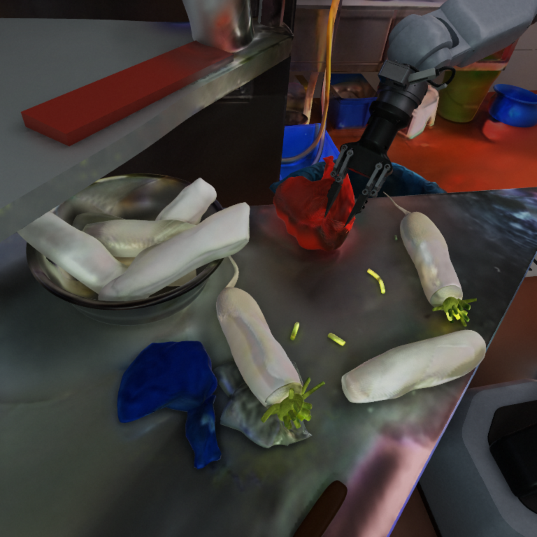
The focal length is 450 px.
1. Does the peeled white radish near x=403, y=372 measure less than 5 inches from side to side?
yes
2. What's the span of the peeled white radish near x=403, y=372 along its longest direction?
approx. 9.1 inches
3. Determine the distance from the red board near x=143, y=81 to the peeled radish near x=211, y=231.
approx. 9.4 inches
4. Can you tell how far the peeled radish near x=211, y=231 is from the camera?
approx. 26.5 inches
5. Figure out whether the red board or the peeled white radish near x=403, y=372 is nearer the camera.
the red board
